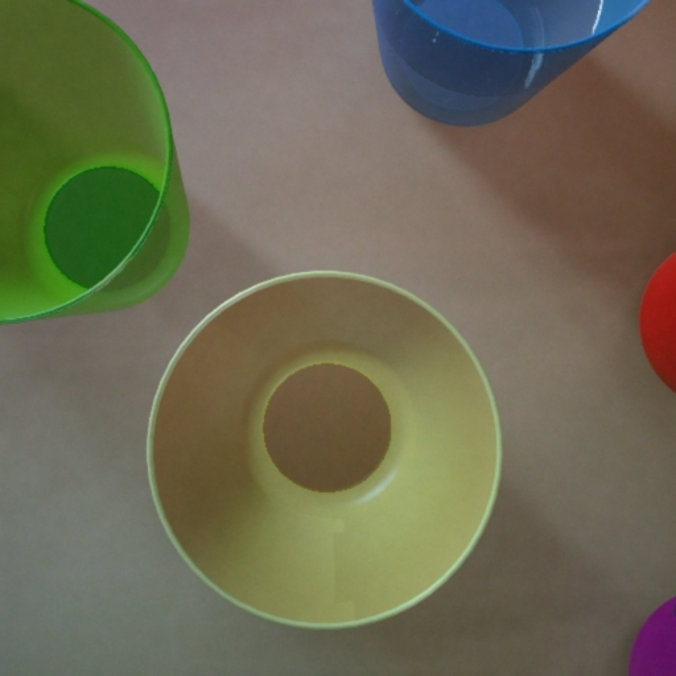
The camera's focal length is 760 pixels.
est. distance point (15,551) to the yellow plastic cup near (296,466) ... 9.5 cm.
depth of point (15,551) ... 24.6 cm.
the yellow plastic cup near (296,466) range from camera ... 24.7 cm.
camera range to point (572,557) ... 24.8 cm.
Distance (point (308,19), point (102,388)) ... 14.2 cm.
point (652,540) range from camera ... 24.8 cm.
